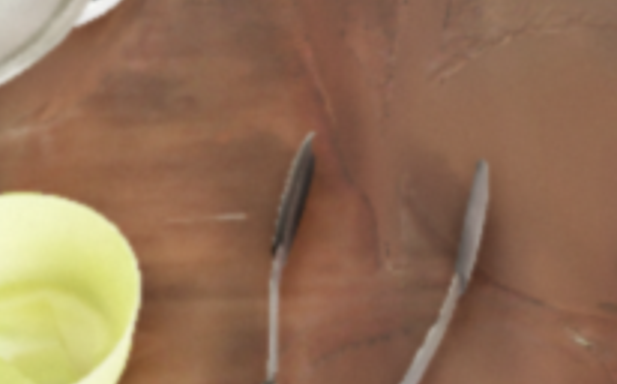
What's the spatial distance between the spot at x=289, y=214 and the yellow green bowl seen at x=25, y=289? 5 inches
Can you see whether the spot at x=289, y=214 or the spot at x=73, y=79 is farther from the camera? The spot at x=73, y=79
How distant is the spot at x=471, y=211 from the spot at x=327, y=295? 3 inches
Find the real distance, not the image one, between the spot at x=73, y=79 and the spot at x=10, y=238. 6 inches
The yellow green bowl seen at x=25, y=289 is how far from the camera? 25 inches
